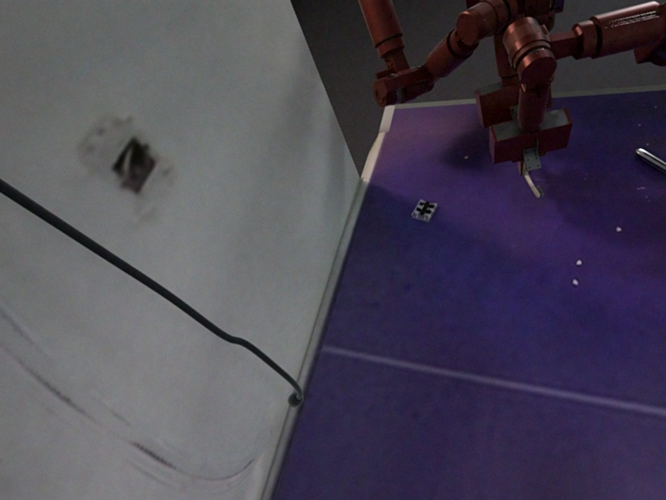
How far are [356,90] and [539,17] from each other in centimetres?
165.4

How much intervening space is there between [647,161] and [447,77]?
1.738m

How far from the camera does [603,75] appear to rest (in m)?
2.163

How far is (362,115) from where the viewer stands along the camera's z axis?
101.14 inches

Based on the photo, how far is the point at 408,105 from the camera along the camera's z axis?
1.319 metres

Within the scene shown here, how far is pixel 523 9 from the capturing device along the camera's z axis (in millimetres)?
1121

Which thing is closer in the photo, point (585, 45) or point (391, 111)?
point (585, 45)

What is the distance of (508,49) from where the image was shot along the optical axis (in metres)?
0.772

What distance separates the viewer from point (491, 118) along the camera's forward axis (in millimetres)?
954

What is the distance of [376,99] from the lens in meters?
1.102

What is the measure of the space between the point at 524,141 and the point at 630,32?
0.233 metres

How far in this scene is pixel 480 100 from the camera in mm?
932

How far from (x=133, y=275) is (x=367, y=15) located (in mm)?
896

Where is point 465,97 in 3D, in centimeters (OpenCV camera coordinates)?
(70.6, -81.4, 238.3)

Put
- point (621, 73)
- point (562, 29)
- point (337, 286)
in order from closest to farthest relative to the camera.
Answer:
point (337, 286), point (621, 73), point (562, 29)

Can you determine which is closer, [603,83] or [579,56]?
[579,56]

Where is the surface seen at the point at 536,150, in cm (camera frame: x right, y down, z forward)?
(40.4, -19.6, 88.4)

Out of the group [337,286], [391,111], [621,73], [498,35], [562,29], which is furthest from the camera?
[562,29]

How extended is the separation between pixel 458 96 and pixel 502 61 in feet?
5.303

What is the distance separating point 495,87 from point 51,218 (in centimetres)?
86.0

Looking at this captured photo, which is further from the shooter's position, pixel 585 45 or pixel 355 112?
pixel 355 112

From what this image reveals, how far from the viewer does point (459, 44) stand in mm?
914

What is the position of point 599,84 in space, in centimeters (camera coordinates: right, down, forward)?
(127.8, -79.3, 213.9)
